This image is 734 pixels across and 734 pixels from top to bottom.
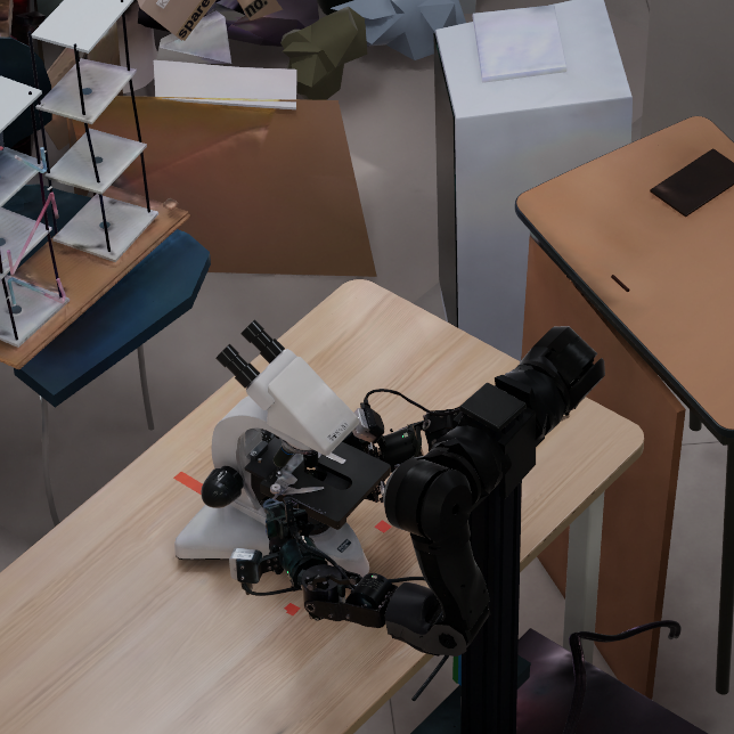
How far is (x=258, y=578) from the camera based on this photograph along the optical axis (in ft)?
13.979

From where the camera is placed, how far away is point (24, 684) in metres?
4.375

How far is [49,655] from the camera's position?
4414mm

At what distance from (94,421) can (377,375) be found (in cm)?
113.5

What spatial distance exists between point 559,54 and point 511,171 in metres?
0.234

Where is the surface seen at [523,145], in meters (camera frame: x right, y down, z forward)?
(0.287, -0.406, 5.486)

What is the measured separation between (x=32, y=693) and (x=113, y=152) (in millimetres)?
1354

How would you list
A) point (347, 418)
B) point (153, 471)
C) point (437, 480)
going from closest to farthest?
point (437, 480) < point (347, 418) < point (153, 471)

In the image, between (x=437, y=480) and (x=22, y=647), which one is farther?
(x=22, y=647)

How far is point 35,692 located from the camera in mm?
4364

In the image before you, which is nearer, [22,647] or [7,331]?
[22,647]

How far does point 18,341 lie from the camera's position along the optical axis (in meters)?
5.282

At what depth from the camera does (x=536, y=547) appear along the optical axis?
4.570 metres

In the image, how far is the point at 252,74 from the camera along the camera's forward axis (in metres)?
6.098

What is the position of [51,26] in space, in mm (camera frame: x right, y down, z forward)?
(-546, -589, 5165)

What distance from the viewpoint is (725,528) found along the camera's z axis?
16.234 feet

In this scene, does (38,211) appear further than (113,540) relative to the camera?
Yes

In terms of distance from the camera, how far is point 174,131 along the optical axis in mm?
6057

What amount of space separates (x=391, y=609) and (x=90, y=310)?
143.7cm

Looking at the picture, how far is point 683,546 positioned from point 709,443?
27.7 cm

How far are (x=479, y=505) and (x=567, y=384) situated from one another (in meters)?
0.205

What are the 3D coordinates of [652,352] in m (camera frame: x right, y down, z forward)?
(0.461, -0.023, 4.854)

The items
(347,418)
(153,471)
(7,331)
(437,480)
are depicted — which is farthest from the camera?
(7,331)
